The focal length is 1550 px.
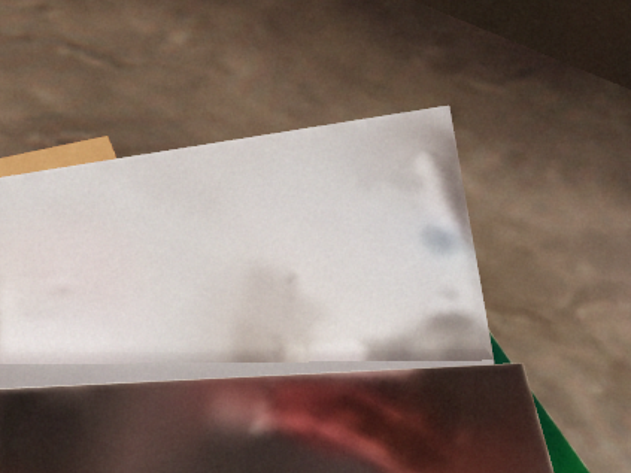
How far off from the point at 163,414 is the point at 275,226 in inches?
2.15

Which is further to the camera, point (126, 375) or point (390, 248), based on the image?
point (390, 248)

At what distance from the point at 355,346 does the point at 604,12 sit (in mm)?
152

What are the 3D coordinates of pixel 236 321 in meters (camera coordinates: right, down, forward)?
(-0.015, 0.016, 0.291)

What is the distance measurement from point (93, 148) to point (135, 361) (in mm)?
155

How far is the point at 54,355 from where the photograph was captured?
0.279 metres

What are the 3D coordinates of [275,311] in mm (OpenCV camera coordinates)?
(-8, 14, 294)

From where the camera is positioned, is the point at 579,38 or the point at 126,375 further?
the point at 579,38

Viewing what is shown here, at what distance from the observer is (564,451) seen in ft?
1.047

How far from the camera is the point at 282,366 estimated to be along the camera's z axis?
28.8 centimetres

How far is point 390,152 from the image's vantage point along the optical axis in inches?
13.11

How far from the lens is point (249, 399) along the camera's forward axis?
0.910ft

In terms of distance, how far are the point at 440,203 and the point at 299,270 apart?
38mm

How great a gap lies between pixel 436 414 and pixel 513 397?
1.6cm

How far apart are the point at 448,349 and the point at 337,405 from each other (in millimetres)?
27

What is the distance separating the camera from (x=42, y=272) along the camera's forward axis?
0.959 feet

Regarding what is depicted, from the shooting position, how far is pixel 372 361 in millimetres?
291

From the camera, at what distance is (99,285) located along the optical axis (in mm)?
292

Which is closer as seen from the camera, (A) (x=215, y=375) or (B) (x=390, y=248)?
(A) (x=215, y=375)

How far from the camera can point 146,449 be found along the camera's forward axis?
26.6cm

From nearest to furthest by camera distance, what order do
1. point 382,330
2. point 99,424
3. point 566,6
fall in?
point 99,424 < point 382,330 < point 566,6

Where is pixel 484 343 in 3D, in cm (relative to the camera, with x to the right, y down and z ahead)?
(3.2, 2.0, 29.7)

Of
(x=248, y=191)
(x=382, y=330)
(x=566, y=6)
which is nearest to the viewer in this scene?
(x=382, y=330)
